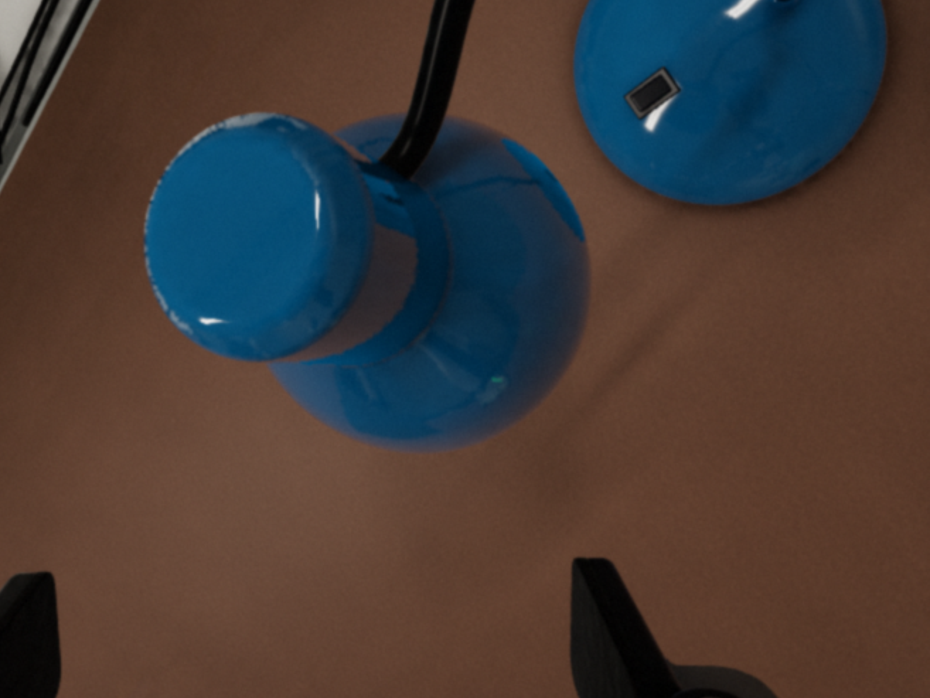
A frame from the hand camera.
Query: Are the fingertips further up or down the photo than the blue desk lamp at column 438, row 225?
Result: down
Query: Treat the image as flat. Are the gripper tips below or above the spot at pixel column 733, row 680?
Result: above
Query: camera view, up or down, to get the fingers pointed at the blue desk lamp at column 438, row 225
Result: up
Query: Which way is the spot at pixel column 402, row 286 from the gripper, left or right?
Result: right
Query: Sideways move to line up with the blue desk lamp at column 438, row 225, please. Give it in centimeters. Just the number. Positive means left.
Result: -2.6
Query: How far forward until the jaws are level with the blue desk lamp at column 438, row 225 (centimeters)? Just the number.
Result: 7.2
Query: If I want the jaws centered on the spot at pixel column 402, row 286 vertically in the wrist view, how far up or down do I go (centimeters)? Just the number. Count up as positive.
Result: 4.7
